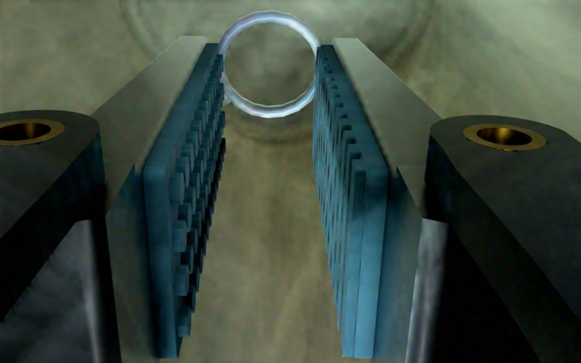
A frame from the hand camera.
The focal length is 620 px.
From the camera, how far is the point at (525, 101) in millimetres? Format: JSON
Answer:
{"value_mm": 139}
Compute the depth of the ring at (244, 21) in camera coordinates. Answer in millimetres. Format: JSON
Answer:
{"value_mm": 106}
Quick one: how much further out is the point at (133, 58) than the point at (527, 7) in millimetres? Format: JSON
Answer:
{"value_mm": 78}
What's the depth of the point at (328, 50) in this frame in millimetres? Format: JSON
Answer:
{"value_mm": 106}
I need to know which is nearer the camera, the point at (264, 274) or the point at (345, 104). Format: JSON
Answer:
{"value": "point at (345, 104)"}
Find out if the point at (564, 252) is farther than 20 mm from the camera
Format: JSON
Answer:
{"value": true}
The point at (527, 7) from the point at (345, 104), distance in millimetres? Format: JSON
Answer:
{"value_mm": 82}
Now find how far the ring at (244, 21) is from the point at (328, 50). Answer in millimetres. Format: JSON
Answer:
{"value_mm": 15}
